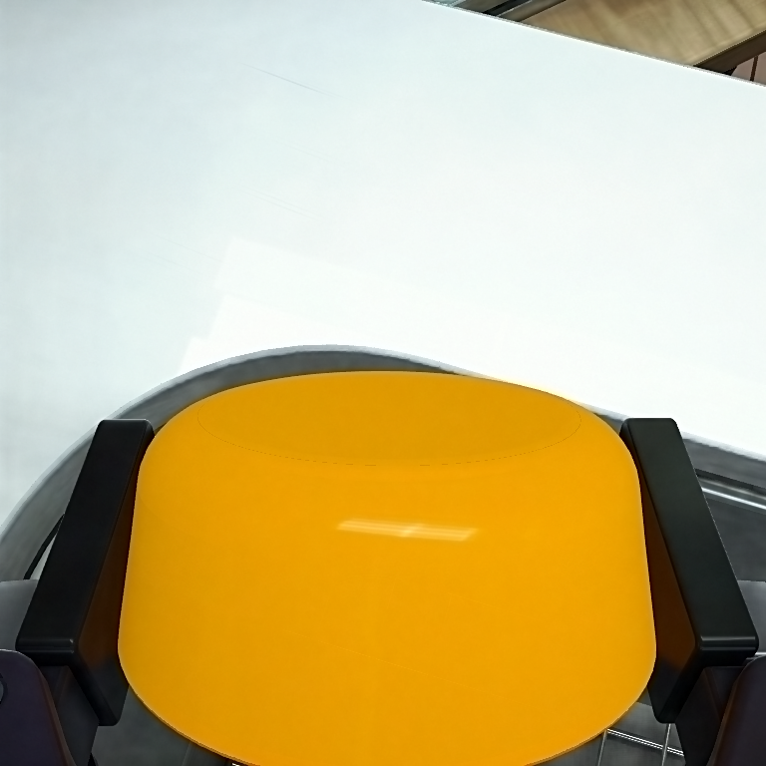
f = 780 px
sideways offset of the sink grid at (624, 734) from fingertips (cm) ... right: 10.6
the sink grid at (624, 734) depth (from camera) (cm) ... 34.6
